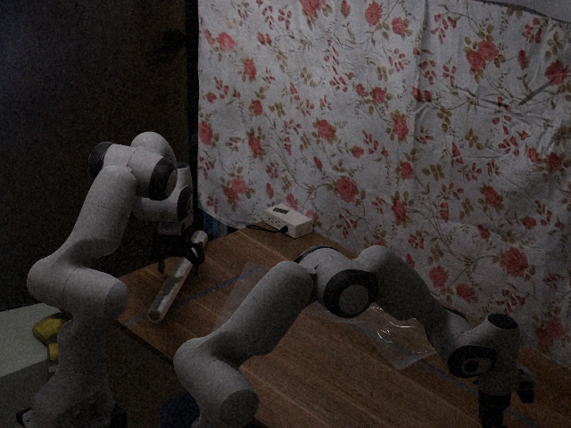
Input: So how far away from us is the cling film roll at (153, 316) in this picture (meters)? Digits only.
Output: 3.88
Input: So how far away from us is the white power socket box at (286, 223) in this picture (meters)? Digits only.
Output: 4.28
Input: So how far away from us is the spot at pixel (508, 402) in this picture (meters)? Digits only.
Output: 3.29
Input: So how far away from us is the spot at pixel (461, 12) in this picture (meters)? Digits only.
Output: 3.64
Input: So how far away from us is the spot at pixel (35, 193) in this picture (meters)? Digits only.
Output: 5.32
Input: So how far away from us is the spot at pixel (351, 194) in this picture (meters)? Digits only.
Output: 4.13
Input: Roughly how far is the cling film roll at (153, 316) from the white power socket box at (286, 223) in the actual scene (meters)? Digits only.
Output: 0.59
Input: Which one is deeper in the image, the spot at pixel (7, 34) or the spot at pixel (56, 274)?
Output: spot at pixel (7, 34)
